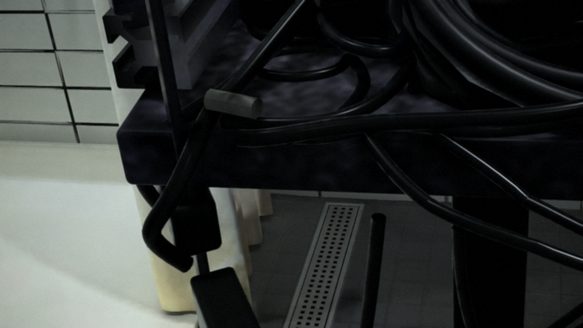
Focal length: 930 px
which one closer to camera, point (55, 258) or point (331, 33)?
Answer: Point (331, 33)
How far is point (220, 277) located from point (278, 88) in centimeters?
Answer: 7.9 cm
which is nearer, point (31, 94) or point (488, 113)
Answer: Point (488, 113)
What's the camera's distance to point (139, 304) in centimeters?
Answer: 147.5 cm
